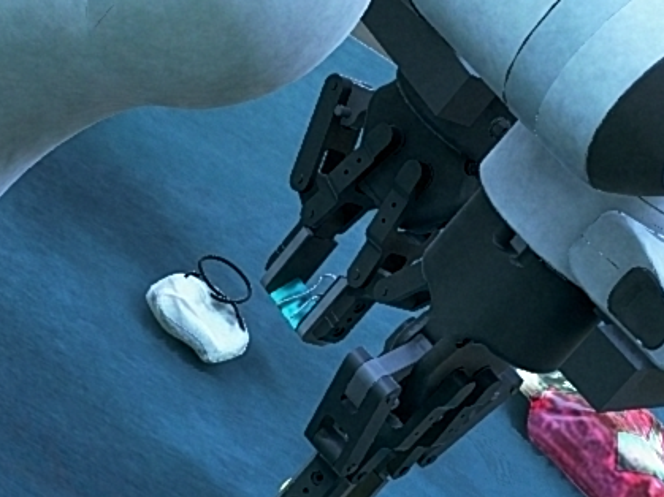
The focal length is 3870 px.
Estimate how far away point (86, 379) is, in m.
1.726
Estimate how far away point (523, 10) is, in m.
1.464
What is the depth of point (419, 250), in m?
1.834
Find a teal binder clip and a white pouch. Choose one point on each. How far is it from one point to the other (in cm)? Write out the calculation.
Teal binder clip: at (293, 296), depth ~ 185.8 cm
White pouch: at (203, 325), depth ~ 180.9 cm
Offset in the image plane ~ 4.3 cm
Depth offset = 185.8 - 180.9 = 4.9 cm
Distance = sqrt(offset in the image plane**2 + depth offset**2) = sqrt(4.3**2 + 4.9**2) = 6.5 cm
